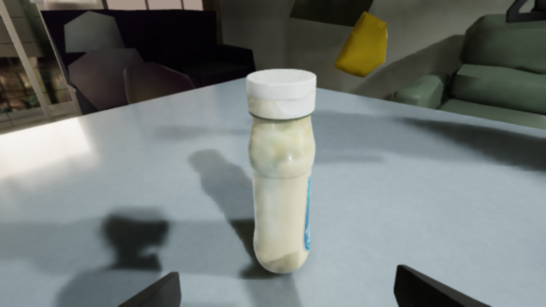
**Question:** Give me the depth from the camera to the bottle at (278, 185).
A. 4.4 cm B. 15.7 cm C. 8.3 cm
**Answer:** B

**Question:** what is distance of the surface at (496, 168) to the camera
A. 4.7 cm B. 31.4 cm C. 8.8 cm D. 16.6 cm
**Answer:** B

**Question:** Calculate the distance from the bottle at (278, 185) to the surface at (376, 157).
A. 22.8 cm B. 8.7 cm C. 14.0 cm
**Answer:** A

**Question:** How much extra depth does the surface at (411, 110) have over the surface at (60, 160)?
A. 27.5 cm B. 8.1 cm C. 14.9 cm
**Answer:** C

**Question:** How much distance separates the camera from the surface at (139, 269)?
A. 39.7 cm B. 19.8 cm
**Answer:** B

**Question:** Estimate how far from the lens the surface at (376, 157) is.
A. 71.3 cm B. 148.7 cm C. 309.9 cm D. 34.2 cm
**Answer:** D

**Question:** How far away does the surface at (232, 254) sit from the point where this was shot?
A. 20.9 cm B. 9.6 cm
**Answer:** A

